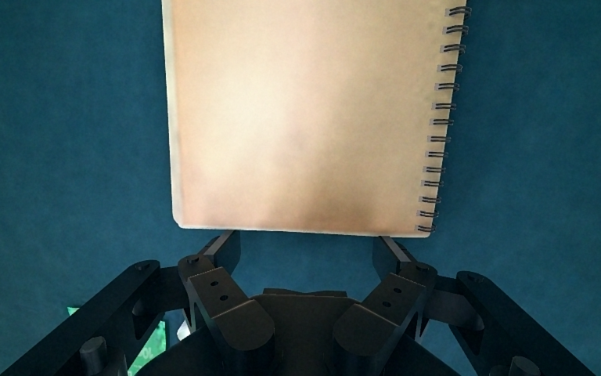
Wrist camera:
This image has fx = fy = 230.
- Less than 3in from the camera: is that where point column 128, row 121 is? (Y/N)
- N
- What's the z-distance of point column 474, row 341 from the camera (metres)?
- 0.085m
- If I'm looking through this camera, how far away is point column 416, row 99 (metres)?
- 0.120m
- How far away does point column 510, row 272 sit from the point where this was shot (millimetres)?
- 165mm
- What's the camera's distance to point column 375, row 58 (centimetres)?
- 11.6cm
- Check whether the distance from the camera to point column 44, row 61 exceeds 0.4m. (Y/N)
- N
